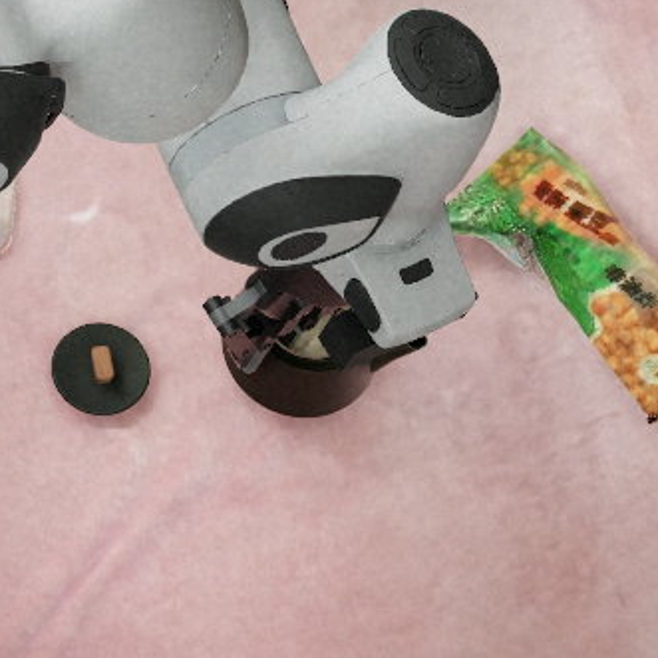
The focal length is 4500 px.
How wide is the dark lid at 100,360 from the gripper's point of view (centimetres)? Tell me briefly.
Answer: Probably around 6 centimetres.
